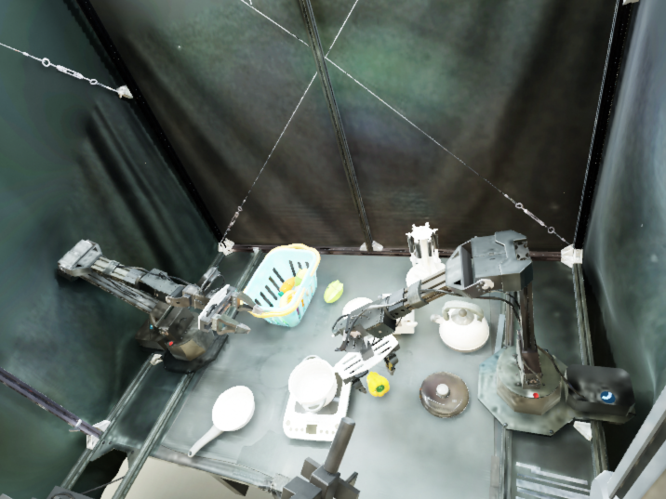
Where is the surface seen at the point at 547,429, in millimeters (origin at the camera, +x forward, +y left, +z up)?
(821, -441, -371)

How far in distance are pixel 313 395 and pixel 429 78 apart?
80.0cm

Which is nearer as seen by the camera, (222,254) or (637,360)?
(637,360)

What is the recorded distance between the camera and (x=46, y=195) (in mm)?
995

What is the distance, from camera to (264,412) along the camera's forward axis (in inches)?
41.29

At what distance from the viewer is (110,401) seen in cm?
115.8

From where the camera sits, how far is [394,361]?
0.924 meters

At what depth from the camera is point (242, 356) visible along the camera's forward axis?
1.199 metres

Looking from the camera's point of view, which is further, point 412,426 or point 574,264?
point 574,264

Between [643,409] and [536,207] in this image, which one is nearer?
[643,409]

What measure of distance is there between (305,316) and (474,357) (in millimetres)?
505

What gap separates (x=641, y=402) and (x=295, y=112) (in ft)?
3.469

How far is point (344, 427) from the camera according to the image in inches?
24.02

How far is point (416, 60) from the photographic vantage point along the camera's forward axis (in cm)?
90.2

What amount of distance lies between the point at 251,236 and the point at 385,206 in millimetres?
553

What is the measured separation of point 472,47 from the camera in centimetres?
85.0

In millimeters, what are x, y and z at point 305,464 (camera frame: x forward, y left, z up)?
(651, 44, -346)

